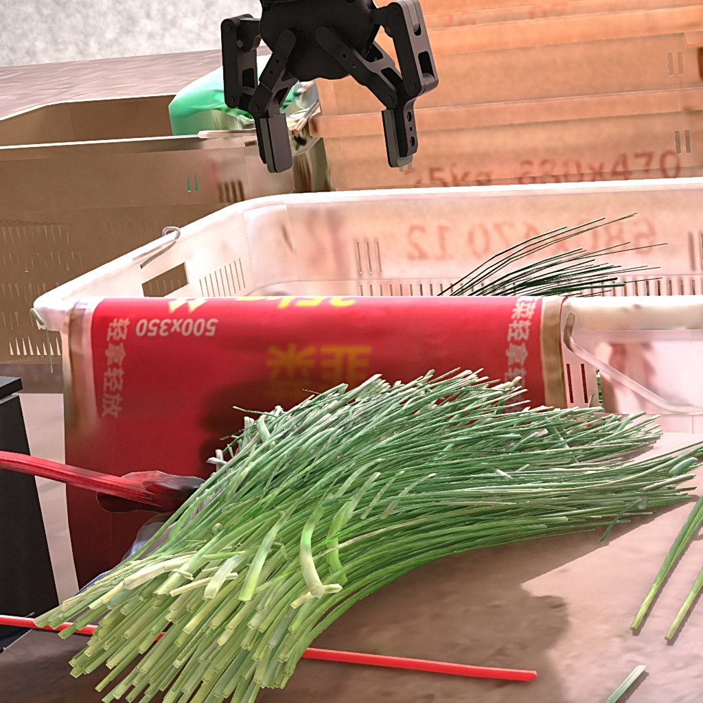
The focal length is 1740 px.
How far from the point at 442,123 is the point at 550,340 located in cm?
106.0

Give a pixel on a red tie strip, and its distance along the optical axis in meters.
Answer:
(489, 671), 0.906 meters

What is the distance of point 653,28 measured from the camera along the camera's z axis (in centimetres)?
224.1

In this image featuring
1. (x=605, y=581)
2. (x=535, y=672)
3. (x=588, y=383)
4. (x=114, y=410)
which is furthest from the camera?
(x=114, y=410)

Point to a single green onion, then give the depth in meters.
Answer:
[684, 534], 1.041 meters

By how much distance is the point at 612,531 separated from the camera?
3.502 feet

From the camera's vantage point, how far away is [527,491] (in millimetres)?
1059

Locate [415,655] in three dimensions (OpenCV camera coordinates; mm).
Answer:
(35, 165, 941)

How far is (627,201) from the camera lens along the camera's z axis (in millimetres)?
1797

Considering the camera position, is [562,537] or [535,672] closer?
[535,672]

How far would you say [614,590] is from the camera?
3.240 ft

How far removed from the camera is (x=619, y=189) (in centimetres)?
179.4

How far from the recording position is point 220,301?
1503 millimetres

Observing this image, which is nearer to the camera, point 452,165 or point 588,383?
point 588,383

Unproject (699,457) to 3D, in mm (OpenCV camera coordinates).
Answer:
(233, 71, 1168)

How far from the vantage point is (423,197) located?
1.89 m

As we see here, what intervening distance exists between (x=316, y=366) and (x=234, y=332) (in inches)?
3.33

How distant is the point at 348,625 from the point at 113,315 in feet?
2.02

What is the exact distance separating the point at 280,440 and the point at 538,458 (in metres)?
0.18
